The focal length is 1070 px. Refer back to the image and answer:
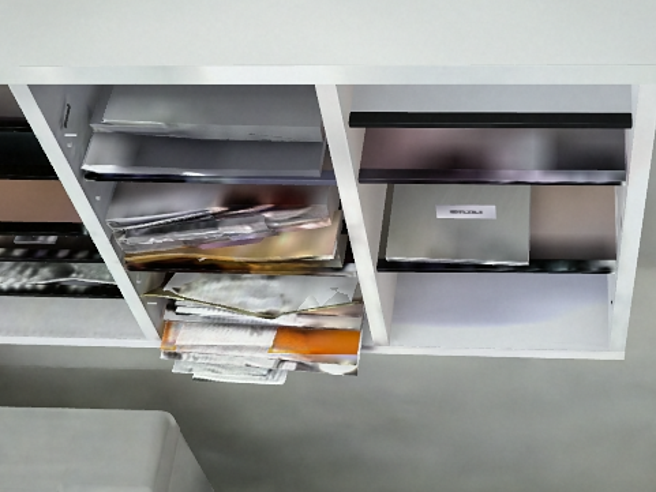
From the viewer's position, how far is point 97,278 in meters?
1.145

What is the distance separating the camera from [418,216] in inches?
41.22

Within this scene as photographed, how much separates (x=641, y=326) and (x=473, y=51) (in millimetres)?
914

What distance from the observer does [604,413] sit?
5.991ft

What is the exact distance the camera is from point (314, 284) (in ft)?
3.658

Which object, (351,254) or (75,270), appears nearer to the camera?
(351,254)

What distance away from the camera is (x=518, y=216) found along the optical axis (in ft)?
3.383

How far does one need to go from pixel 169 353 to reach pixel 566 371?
802 mm

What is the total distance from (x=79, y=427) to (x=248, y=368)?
55.1 cm

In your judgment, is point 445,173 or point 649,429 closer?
point 445,173

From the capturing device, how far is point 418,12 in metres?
0.837

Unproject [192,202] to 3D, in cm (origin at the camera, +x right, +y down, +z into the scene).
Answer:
(-12.3, -4.0, 100.8)

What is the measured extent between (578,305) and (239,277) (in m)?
0.361

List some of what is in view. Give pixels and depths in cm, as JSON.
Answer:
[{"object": "flat stationery", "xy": [291, 251], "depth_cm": 99.1}]

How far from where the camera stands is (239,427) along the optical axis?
204.0cm

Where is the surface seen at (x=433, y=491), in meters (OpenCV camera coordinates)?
(0.215, 0.505, 2.175)

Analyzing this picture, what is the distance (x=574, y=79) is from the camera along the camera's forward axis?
2.590 ft

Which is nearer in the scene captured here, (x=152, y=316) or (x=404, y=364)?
(x=152, y=316)
